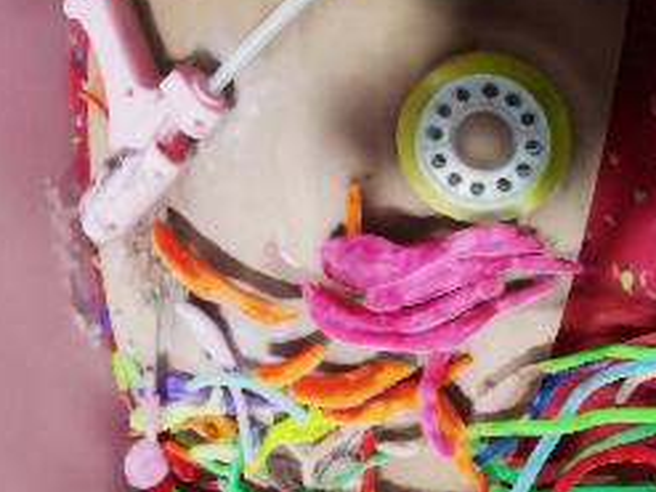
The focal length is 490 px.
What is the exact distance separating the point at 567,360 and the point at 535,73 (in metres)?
0.12

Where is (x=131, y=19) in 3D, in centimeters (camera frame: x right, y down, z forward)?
(-9.7, -10.6, 20.4)

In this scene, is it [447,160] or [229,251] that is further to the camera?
[229,251]

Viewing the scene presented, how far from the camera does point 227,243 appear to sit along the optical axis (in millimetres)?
240

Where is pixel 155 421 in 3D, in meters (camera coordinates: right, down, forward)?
(-0.114, 0.110, 0.288)

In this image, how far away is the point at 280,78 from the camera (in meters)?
0.20

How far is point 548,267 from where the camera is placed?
0.18 metres

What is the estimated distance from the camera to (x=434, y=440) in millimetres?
204

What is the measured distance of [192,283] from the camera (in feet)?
0.77

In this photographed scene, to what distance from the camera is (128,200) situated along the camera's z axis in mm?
222

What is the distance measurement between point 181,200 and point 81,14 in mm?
108

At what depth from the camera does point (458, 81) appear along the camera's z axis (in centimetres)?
17.0

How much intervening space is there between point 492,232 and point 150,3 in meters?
0.20

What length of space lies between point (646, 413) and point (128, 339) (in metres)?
0.29

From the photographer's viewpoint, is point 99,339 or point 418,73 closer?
point 418,73

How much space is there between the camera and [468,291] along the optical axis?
0.19 meters

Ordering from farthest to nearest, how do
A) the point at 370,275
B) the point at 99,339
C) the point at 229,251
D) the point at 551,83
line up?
1. the point at 99,339
2. the point at 229,251
3. the point at 370,275
4. the point at 551,83
